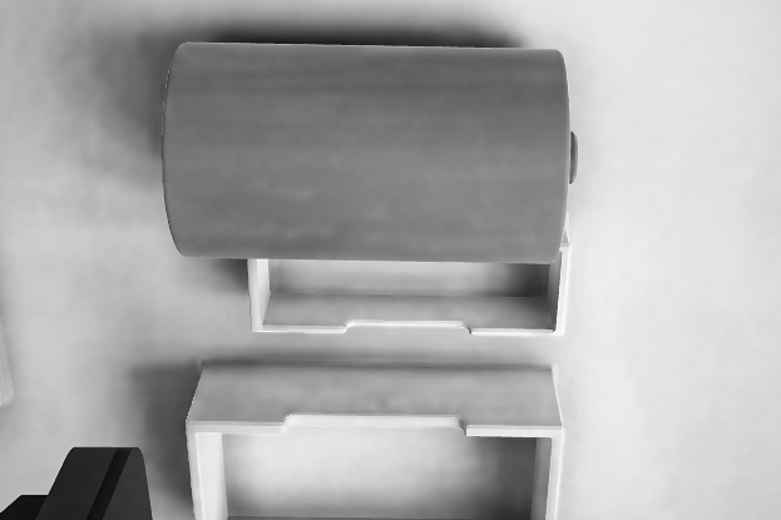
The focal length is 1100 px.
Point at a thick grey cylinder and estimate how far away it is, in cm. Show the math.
Pixel: (493, 118)
Edges: (161, 149), (577, 156)
Size in the image = √((577 - 161)² + (156 - 149)²) = 416 px
True size ≈ 5.8 cm
Distance from the camera = focal length × true size / size in the image = 1100 × 5.8 / 416 = 15.3 cm
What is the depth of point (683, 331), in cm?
20.5
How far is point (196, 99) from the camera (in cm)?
15.5
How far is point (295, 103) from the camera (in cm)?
15.5
